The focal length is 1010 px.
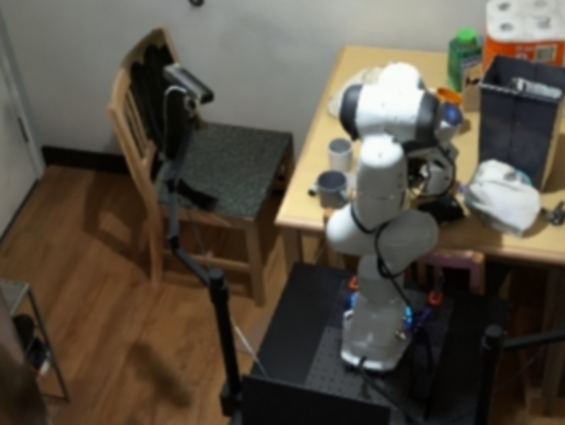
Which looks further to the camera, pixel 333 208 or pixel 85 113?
pixel 85 113

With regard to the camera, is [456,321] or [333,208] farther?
[333,208]

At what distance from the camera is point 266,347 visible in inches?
104.13

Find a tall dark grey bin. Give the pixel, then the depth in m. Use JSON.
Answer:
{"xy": [505, 131], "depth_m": 2.884}

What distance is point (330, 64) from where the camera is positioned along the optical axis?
3.704m

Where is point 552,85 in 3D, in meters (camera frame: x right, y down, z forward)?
(0.739, -0.343, 2.879)

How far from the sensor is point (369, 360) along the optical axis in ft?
8.297

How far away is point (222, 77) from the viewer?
3876mm

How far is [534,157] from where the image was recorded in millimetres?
2903

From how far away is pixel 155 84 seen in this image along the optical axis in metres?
3.603

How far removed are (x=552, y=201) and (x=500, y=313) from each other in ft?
1.502

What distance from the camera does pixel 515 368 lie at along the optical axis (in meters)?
3.502

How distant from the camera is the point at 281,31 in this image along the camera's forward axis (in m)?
3.662

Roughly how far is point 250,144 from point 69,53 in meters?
0.862

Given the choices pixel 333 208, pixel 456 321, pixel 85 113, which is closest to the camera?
pixel 456 321

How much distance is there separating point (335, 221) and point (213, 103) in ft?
5.634

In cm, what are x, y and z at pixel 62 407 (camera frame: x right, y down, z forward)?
(-77.7, 69.0, 349.7)

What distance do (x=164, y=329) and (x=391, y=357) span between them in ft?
4.565
